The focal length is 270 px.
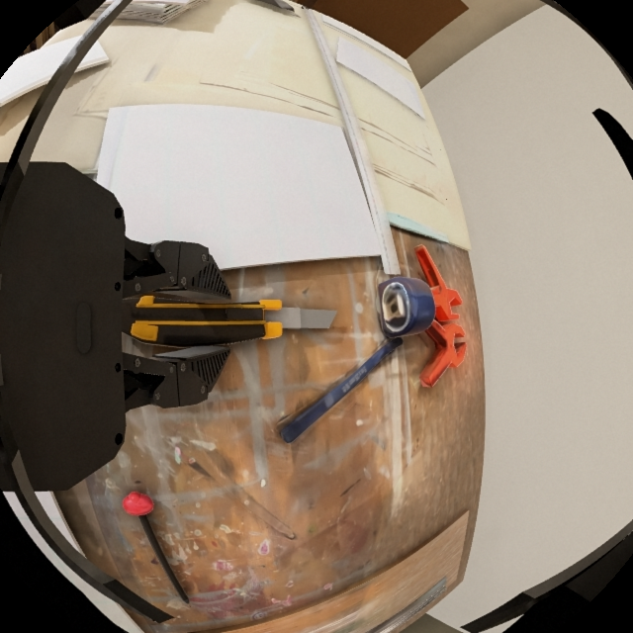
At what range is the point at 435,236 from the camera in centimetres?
39.1

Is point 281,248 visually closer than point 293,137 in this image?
Yes

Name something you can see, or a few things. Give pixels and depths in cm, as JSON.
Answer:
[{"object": "narrow white strip", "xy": [386, 51], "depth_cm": 53.1}, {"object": "black rod", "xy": [140, 501], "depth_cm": 14.4}, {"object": "white sheet", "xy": [390, 83], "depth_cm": 45.7}]

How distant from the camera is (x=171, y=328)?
0.586ft

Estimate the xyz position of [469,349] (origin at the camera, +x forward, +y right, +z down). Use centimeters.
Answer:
(40.3, 25.4, 5.5)

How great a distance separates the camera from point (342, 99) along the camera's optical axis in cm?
34.8

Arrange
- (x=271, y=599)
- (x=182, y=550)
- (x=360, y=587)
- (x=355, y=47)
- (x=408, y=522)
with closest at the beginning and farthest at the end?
(x=182, y=550)
(x=271, y=599)
(x=360, y=587)
(x=408, y=522)
(x=355, y=47)

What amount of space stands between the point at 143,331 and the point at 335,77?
50.2 cm

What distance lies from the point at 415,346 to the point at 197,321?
261 mm

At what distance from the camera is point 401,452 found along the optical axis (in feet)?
0.963

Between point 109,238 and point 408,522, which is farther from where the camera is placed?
point 408,522

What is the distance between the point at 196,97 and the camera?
22.6 cm

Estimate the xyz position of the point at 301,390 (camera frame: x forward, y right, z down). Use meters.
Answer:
(0.245, -0.014, 0.068)

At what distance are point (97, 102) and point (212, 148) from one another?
6.55 inches

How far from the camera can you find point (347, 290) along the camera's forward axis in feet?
0.954

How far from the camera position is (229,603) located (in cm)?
15.7

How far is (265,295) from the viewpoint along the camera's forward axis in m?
0.243

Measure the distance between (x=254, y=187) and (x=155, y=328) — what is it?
16.1 cm
